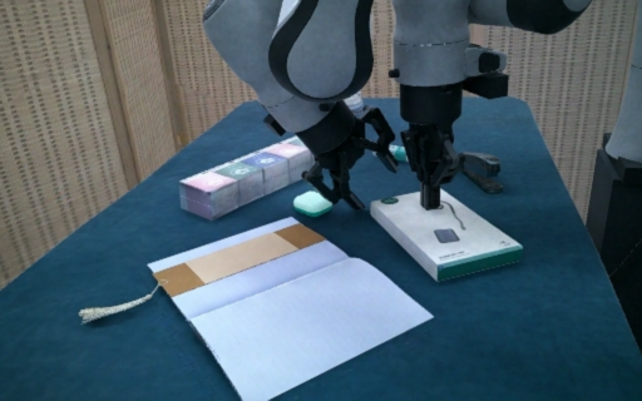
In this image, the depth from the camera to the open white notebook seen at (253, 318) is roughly 21.1 inches.
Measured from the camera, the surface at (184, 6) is 69.2 inches away.
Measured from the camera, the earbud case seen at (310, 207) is 30.0 inches away.
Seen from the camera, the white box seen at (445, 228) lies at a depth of 26.3 inches.
